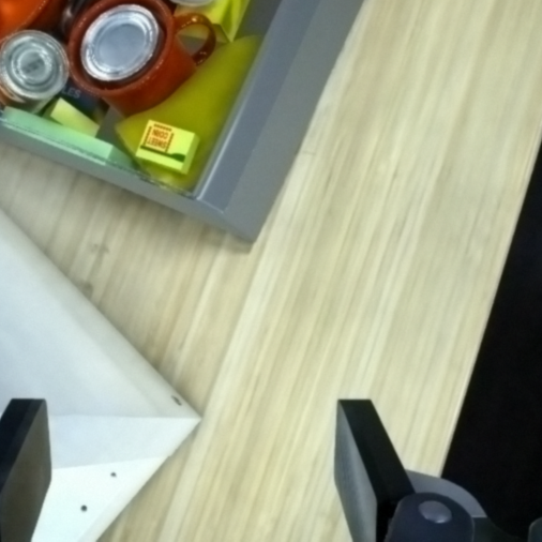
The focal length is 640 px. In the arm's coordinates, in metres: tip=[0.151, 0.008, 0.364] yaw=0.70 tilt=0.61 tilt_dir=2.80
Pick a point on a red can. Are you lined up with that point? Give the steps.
Red can: pixel (29, 80)
Where the gripper would land if lowered vertically: (357, 427)
Gap right in the picture ≈ -0.221 m
Gap up in the picture ≈ 0.256 m
Picture right, in the arm's axes = (cos(yaw), sin(yaw)) = (cos(0.70), sin(0.70)) = (0.765, 0.644)
Picture up, in the arm's axes = (-sin(yaw), cos(yaw)) = (-0.644, 0.765)
Move = gap right × picture right + gap up × picture up = -0.221 × (0.765, 0.644) + 0.256 × (-0.644, 0.765) = (-0.334, 0.054) m
Goal = tip + move = (0.151, 0.008) + (-0.334, 0.054) = (-0.183, 0.062) m
Length of the move = √((-0.334)² + 0.054²) = 0.338 m
Lined up (within 0.02 m)? 0.338 ≥ 0.02, so no
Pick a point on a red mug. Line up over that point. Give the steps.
Red mug: pixel (174, 57)
Where the gripper would land if lowered vertically: (357, 427)
Gap right in the picture ≈ -0.115 m
Gap up in the picture ≈ 0.276 m
Picture right, in the arm's axes = (cos(yaw), sin(yaw)) = (cos(0.70), sin(0.70)) = (0.765, 0.644)
Picture up, in the arm's axes = (-sin(yaw), cos(yaw)) = (-0.644, 0.765)
Move = gap right × picture right + gap up × picture up = -0.115 × (0.765, 0.644) + 0.276 × (-0.644, 0.765) = (-0.266, 0.137) m
Goal = tip + move = (0.151, 0.008) + (-0.266, 0.137) = (-0.115, 0.145) m
Length of the move = √((-0.266)² + 0.137²) = 0.299 m
Lined up before moving (within 0.02 m)? 0.299 ≥ 0.02, so no
